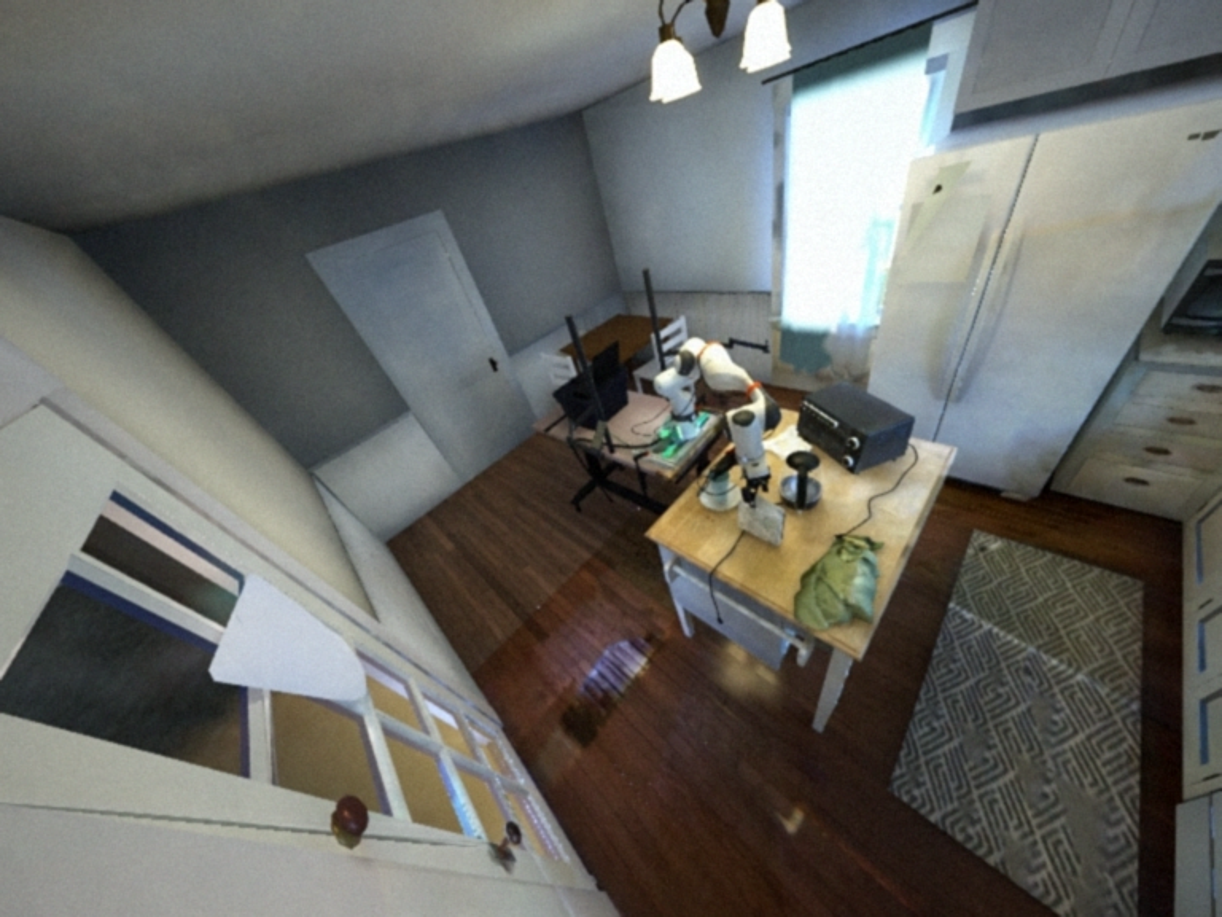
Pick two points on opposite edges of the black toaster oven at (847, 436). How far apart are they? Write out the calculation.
Real size ≈ 30.4 cm
Edges: (835, 460), (870, 394)
Size in the image = √((870 − 835)² + (460 − 394)²) = 75 px
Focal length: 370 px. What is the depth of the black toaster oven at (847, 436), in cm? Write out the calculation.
Depth = focal length × real size ÷ size in the image = 370 × 30.4 ÷ 75 = 150.0 cm
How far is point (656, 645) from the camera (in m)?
2.095
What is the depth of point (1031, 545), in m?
2.000
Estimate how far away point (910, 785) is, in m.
1.447
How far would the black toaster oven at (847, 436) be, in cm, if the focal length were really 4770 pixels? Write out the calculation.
Depth = focal length × real size ÷ size in the image = 4770 × 30.4 ÷ 75 = 1933.4 cm
